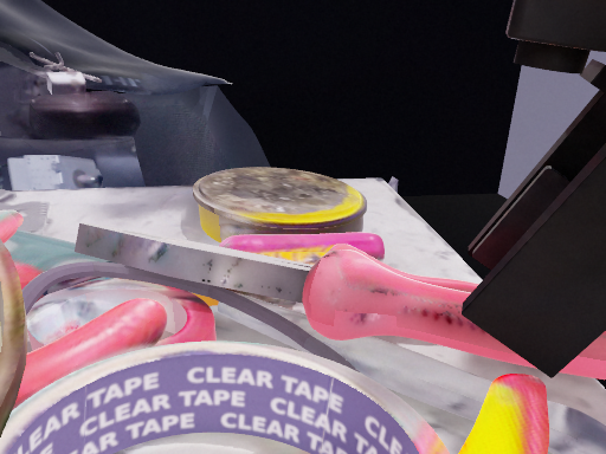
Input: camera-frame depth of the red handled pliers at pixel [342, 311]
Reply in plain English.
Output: Along the camera's viewing axis, the red handled pliers at pixel [342, 311] are 18.1 cm out.
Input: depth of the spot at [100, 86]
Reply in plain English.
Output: Along the camera's viewing axis, the spot at [100, 86] is 123.5 cm out.
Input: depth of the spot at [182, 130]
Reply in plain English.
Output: Along the camera's viewing axis, the spot at [182, 130] is 137.9 cm out.
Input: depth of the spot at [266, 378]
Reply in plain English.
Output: Along the camera's viewing axis, the spot at [266, 378] is 16.4 cm out.
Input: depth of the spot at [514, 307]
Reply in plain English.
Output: Along the camera's viewing axis, the spot at [514, 307] is 14.8 cm out.
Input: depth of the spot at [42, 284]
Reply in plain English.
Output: Along the camera's viewing axis, the spot at [42, 284] is 19.2 cm out.
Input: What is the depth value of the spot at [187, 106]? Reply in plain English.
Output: As far as I can tell, the spot at [187, 106] is 138.7 cm from the camera.
